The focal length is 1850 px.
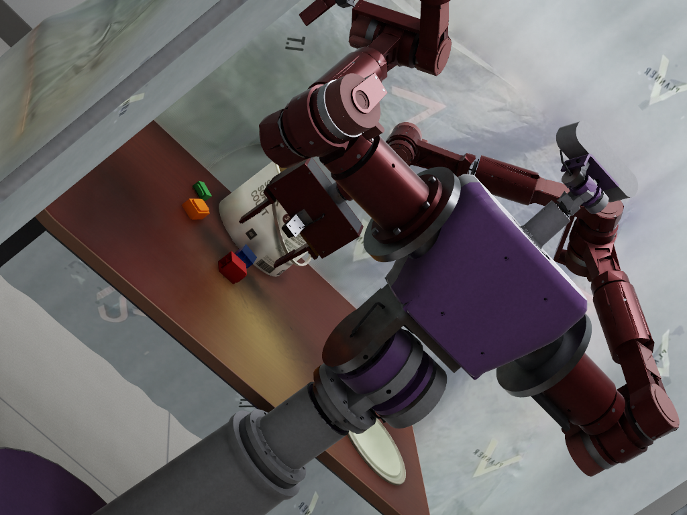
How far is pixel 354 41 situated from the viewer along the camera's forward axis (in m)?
2.992

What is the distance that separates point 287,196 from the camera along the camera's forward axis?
3.193 meters

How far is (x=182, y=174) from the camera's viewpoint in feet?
10.902

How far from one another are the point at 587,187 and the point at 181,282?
68.3 cm

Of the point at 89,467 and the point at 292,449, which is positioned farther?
the point at 89,467

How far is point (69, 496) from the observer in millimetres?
3225

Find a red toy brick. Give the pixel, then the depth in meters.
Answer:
[225,267], 3.173 meters

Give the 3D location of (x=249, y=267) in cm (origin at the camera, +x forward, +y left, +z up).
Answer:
(330.8, 16.7, -1.9)

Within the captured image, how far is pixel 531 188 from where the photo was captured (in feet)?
10.291

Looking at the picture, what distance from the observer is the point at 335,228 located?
126.06 inches

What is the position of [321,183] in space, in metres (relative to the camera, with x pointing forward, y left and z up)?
(3.176, 0.039, 0.127)

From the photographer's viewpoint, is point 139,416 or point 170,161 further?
point 139,416

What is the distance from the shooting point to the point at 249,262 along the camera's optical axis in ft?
10.746

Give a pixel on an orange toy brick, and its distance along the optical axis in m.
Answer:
(195, 208), 3.215 m

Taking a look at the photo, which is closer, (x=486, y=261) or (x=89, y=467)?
(x=486, y=261)

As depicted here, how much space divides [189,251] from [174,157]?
0.275 metres

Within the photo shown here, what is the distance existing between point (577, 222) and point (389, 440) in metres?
0.525

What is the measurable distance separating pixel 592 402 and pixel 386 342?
0.339 m

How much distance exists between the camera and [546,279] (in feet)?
9.086
